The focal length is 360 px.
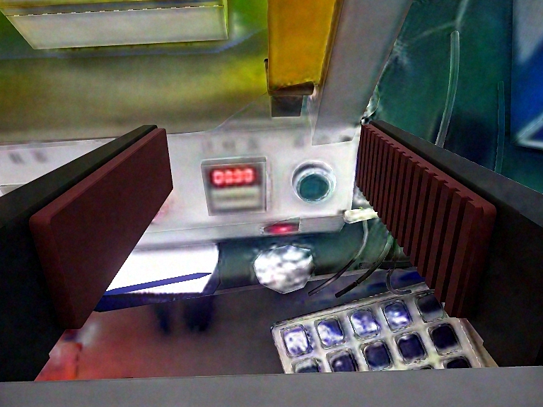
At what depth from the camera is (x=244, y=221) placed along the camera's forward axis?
0.319 m

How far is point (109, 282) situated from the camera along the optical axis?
0.072 m

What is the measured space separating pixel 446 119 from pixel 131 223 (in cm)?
33.8

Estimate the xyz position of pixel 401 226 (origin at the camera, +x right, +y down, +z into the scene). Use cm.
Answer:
(3.1, 0.5, 8.4)

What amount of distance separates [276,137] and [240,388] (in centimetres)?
25.1

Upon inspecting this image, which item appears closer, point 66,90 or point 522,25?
point 66,90

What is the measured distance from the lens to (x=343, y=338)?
66.7 cm

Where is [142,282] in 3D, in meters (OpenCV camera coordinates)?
(-0.131, 0.080, 0.365)

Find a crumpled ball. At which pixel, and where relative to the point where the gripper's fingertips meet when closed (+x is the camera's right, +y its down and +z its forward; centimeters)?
(287,260), offset (1.8, 7.4, 23.2)

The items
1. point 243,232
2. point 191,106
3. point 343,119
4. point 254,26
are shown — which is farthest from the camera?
point 243,232

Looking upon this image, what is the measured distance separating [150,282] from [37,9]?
9.54 inches

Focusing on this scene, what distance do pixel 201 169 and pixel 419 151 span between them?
0.220 m

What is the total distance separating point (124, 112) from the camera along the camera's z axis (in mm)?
264

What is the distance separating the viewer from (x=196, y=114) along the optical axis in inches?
10.46

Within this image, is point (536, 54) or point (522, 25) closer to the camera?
point (536, 54)

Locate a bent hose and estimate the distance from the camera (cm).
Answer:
(454, 56), 41.3 cm

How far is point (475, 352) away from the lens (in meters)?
0.675

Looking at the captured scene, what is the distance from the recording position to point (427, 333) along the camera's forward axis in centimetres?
66.2

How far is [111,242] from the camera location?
0.074 m
